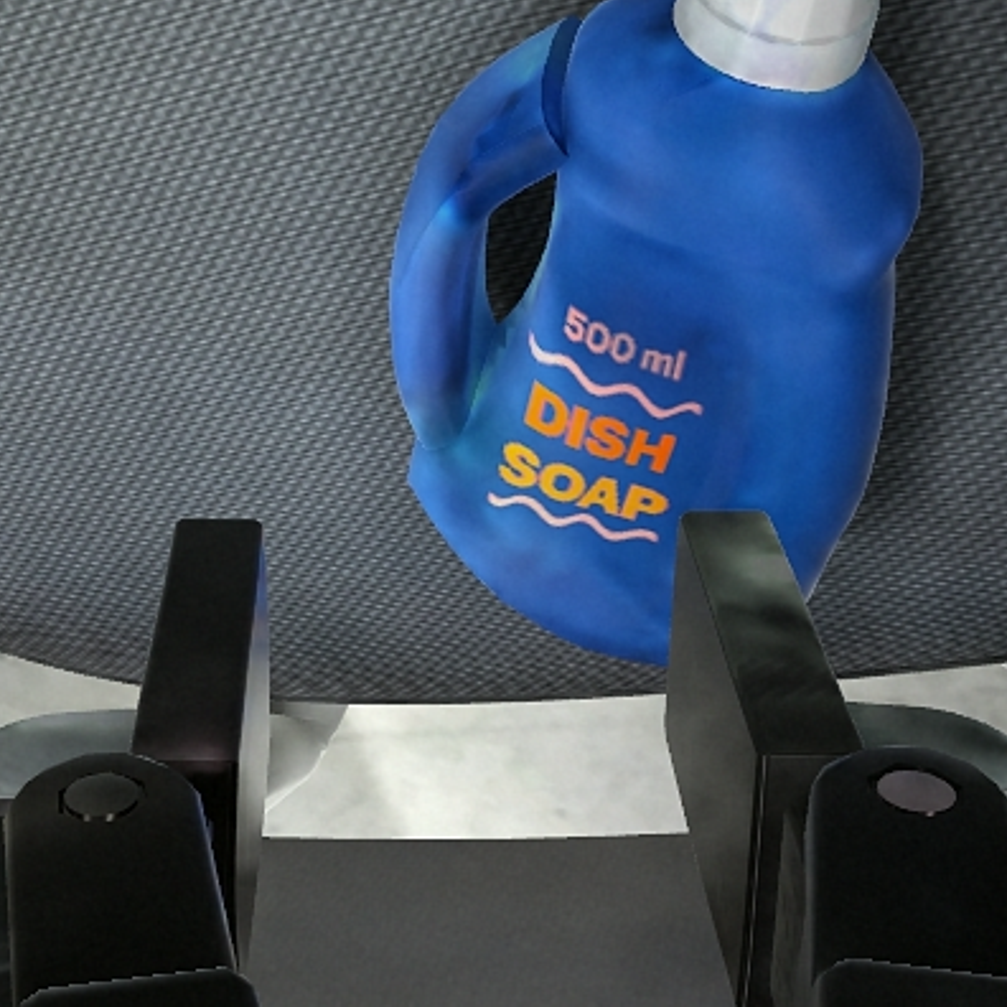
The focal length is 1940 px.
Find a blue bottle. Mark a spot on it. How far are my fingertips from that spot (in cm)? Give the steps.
Where the fingertips would meet: at (467, 623), depth ≈ 16.3 cm
Blue bottle: at (736, 319), depth ≈ 25.1 cm
Forward = object depth - fingertip depth = 25.1 - 16.3 = 8.8 cm
Right of the fingertips ≈ 4.0 cm
Down from the fingertips ≈ -3.4 cm
Distance = √(forward² + right² + down²) = √(8.8² + 4.0² + (-3.4)²) = 10.2 cm
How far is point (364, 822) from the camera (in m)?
1.136
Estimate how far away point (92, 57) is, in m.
0.295
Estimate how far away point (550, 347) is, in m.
0.267
